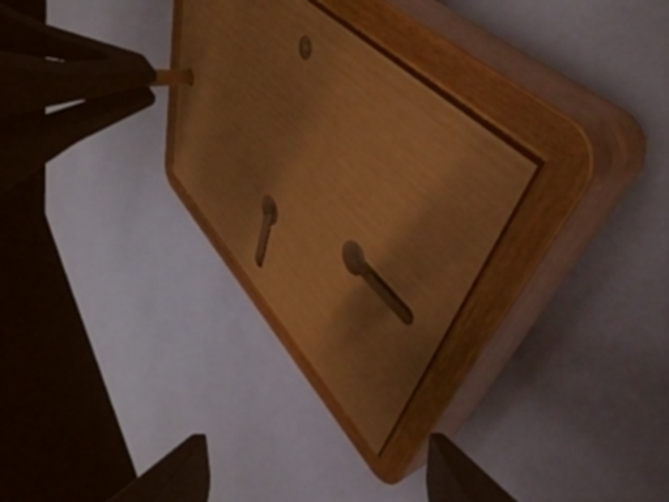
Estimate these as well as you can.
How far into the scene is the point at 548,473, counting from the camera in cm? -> 13.9cm
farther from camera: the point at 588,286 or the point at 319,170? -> the point at 319,170
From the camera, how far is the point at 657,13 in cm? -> 9.7cm
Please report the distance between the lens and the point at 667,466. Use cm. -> 11.4cm
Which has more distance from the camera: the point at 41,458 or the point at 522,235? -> the point at 41,458
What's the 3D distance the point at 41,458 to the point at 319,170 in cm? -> 146.6cm
